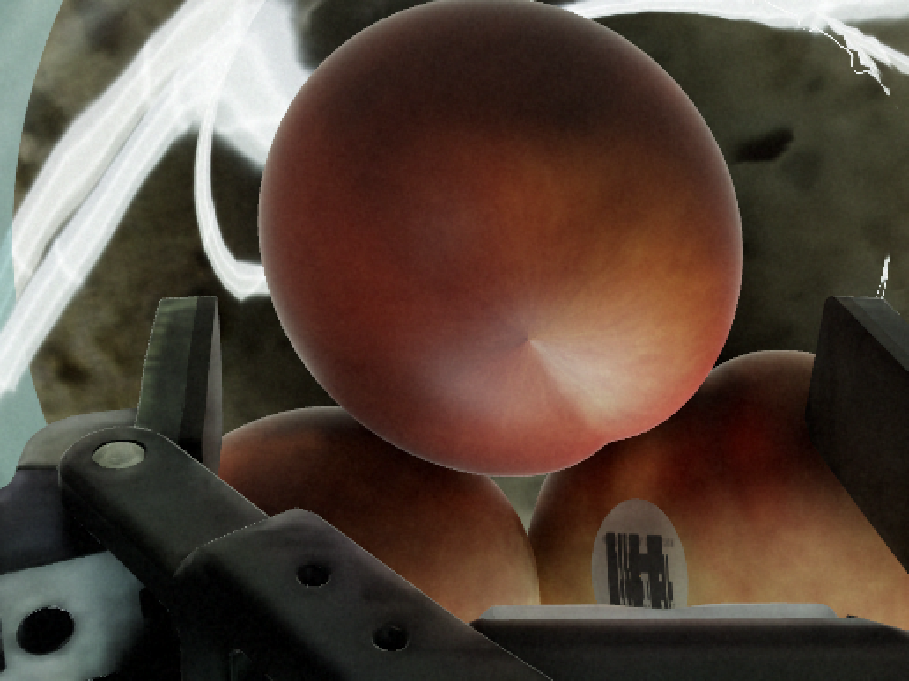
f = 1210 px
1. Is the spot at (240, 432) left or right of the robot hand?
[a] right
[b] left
b
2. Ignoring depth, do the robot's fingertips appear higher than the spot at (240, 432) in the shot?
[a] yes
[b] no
a
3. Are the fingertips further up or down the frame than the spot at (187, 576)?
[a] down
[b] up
b
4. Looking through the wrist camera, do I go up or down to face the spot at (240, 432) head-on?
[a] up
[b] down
b
